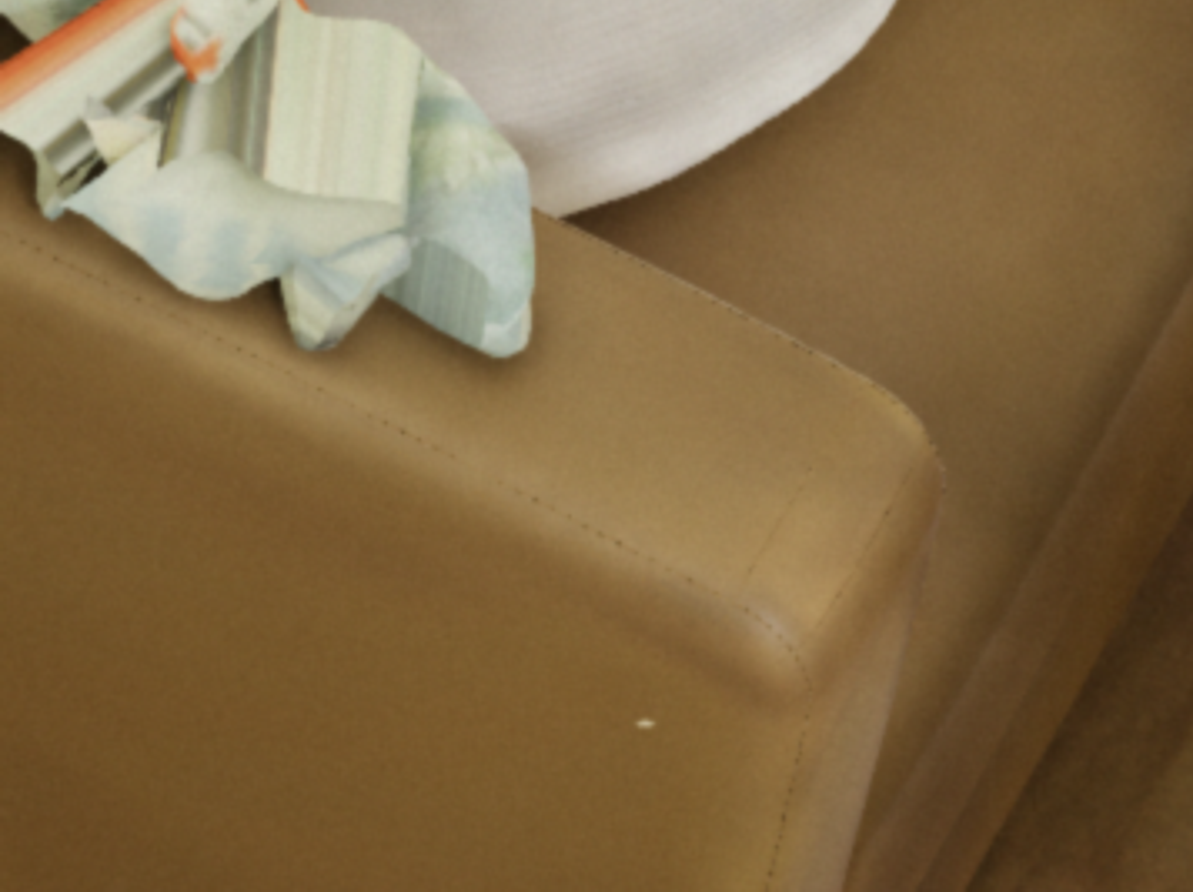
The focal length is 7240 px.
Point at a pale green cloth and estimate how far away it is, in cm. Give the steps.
Position in the image: (195, 101)
Edge pixels: (180, 287), (313, 13)
Apparent size = √((313 − 180)² + (287 − 13)²) = 305 px
True size ≈ 9.0 cm
Depth = focal length × true size ÷ apparent size = 7240 × 9.0 ÷ 305 = 213.6 cm
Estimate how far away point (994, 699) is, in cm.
250.5
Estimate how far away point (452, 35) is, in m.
2.315
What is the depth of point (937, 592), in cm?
242.2
